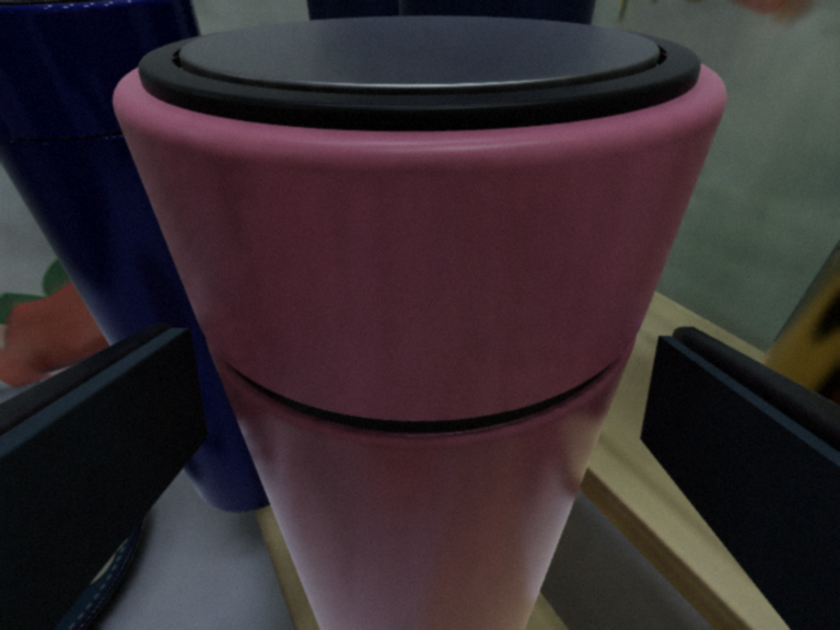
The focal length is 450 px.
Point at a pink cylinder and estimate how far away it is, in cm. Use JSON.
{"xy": [401, 220], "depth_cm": 3.0}
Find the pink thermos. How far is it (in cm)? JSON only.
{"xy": [352, 502], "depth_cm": 5.4}
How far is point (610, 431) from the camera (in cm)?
14.7
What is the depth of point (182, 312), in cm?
15.4
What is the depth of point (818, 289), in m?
0.102
